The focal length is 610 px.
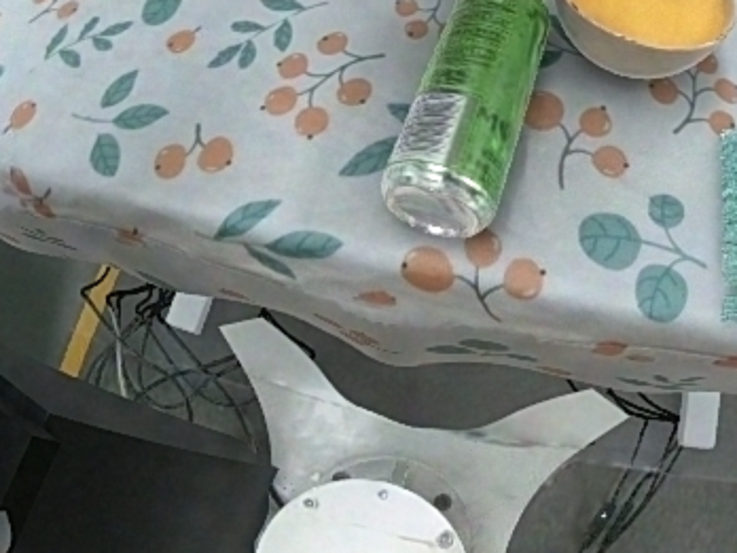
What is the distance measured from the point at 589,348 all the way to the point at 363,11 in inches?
9.99

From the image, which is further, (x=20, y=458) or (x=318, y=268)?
(x=318, y=268)

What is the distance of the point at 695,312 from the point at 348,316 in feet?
0.634

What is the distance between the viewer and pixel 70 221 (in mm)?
369

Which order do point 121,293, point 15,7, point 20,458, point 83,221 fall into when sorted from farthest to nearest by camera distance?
point 121,293
point 15,7
point 83,221
point 20,458

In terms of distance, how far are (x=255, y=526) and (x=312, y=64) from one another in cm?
65.6

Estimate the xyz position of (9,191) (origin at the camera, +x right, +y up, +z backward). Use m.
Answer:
(-0.251, 0.052, -0.372)

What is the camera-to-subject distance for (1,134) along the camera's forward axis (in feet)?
1.198

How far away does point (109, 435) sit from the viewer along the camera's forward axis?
1.198 ft

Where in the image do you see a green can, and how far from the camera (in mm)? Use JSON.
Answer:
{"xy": [464, 81], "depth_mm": 276}

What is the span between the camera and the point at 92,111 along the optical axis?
1.192ft

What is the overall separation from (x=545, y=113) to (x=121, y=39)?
11.57 inches

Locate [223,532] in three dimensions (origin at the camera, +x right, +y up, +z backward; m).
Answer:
(-0.175, -0.304, -0.667)

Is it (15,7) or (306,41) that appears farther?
(15,7)

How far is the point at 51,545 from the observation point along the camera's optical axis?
13.17 inches

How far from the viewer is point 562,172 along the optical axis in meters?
0.316

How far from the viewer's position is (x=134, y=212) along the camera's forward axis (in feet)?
1.133

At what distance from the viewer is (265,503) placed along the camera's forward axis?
0.800 meters
